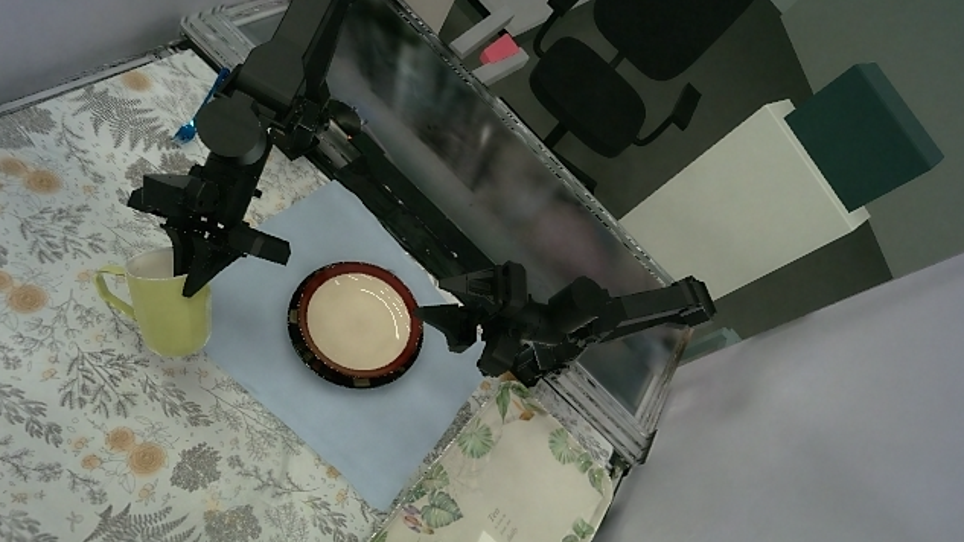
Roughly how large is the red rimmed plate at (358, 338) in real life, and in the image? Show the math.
Actual size ~ 20.3 cm
Edge pixels: (315, 275), (403, 363)
Size in the image = sqrt((403 - 315)**2 + (363 - 275)**2) = 124 px
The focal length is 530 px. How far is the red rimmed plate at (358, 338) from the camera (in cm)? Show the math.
Depth = focal length * actual size / size in the image = 530 * 20.3 / 124 = 86.8 cm
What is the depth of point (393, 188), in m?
1.068
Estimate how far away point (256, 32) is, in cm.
106.0
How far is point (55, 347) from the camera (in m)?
0.694
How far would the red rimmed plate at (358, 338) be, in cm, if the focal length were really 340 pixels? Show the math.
Depth = focal length * actual size / size in the image = 340 * 20.3 / 124 = 55.7 cm
